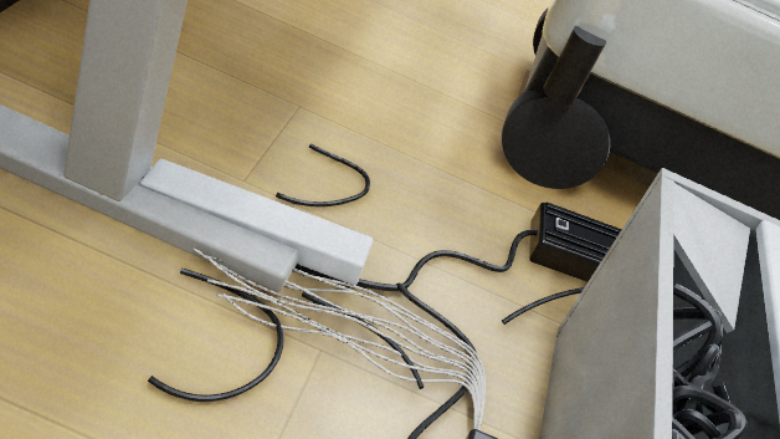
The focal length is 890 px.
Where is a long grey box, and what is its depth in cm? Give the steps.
Location: (237, 208)
Opposite edges: (143, 178), (364, 262)
Span in the image = √((364 - 143)² + (262 - 178)²) = 236 px
Real span ≈ 27.0 cm
Distance from the camera = focal length · real span / span in the image = 890 · 27.0 / 236 = 101.8 cm
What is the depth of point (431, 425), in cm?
93.5
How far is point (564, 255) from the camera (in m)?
1.19
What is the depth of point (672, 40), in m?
1.18
